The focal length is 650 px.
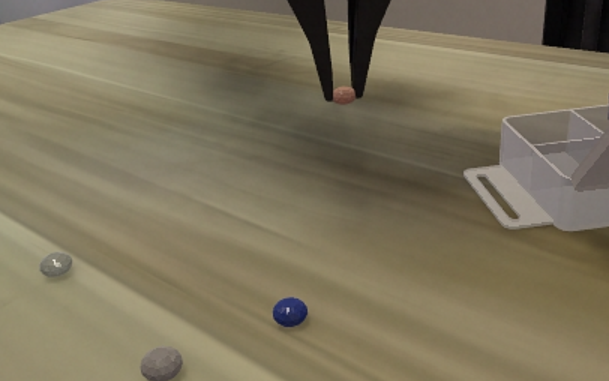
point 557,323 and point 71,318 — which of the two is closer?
point 557,323

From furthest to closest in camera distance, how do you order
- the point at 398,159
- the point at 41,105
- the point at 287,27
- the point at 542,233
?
1. the point at 287,27
2. the point at 41,105
3. the point at 398,159
4. the point at 542,233

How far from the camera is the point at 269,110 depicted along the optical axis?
381 mm

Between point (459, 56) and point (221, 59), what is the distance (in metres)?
0.173

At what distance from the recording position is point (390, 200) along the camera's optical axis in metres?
0.274

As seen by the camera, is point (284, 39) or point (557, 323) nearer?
point (557, 323)

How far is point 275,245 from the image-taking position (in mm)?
250

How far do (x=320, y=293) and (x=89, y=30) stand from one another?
1.557ft

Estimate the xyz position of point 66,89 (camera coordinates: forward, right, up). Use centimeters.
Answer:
(44.9, -16.5, 7.0)

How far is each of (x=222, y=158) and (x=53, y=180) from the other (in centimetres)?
8.3

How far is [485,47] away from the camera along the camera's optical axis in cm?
45.9

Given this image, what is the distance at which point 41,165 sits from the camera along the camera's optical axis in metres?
0.335

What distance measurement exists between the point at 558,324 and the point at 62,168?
0.245m

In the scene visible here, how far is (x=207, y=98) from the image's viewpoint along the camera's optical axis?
0.409 metres

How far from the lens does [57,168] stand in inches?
13.01

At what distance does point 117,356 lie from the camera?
201 mm

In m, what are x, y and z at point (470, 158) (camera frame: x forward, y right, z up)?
(0.304, 0.077, 0.015)

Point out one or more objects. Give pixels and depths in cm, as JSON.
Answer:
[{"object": "blue gemstone", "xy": [282, 312], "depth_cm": 20.4}]
